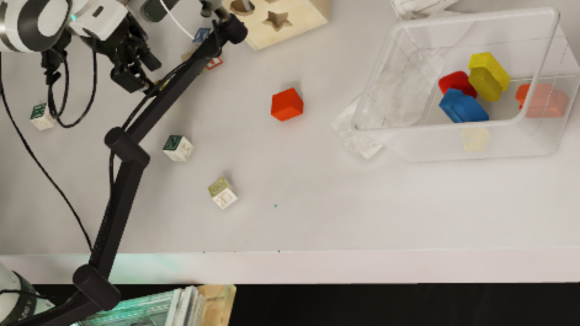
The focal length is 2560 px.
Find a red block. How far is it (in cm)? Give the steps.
Position in the image: (280, 108)
Opposite edges: (270, 110), (301, 99)
Size in the image = sqrt((301 - 270)**2 + (110 - 99)**2) = 33 px
Physical size ~ 5.1 cm
Distance from the camera = focal length * physical size / size in the image = 2560 * 5.1 / 33 = 395.6 cm
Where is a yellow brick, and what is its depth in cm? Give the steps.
Position in the image: (479, 75)
Opposite edges: (470, 56), (501, 93)
Size in the image = sqrt((501 - 470)**2 + (93 - 56)**2) = 48 px
Physical size ~ 6.8 cm
Distance from the camera = focal length * physical size / size in the image = 2560 * 6.8 / 48 = 362.7 cm
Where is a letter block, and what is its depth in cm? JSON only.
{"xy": [174, 143], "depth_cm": 402.5}
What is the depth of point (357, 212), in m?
3.715
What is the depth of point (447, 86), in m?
3.686
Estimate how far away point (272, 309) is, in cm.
532.9
